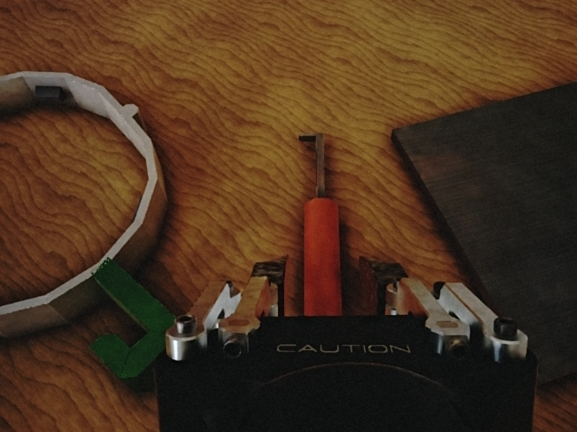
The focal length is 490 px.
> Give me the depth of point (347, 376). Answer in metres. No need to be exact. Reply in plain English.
Point (347, 376) has a depth from the camera of 0.09 m.
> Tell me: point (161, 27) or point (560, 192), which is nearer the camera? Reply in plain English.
Of point (161, 27) and point (560, 192), the shallower in depth is point (560, 192).
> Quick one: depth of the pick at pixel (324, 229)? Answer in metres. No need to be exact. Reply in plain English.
The pick at pixel (324, 229) sits 0.24 m from the camera.
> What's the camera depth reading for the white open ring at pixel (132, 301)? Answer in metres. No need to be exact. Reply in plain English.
From where the picture was taken, the white open ring at pixel (132, 301) is about 0.21 m away.
